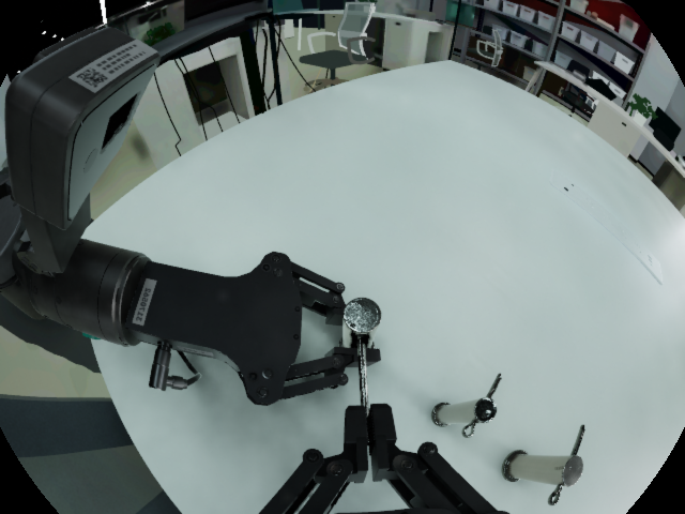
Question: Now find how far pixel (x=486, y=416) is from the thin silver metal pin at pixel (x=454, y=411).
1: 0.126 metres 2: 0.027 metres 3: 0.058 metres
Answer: 2

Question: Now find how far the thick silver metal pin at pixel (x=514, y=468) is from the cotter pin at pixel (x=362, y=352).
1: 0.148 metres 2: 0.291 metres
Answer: 1

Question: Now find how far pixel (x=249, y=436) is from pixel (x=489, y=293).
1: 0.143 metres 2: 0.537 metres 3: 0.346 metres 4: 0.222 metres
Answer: 4

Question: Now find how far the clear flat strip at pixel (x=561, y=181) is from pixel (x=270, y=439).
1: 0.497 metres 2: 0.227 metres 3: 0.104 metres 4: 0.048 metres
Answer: 1

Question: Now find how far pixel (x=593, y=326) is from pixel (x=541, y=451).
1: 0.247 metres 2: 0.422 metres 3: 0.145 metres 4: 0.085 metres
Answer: 3

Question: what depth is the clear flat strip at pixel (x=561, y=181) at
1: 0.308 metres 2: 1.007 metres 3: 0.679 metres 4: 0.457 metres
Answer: 1

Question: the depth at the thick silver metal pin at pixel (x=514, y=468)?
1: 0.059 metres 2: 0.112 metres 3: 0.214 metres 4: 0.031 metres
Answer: 2

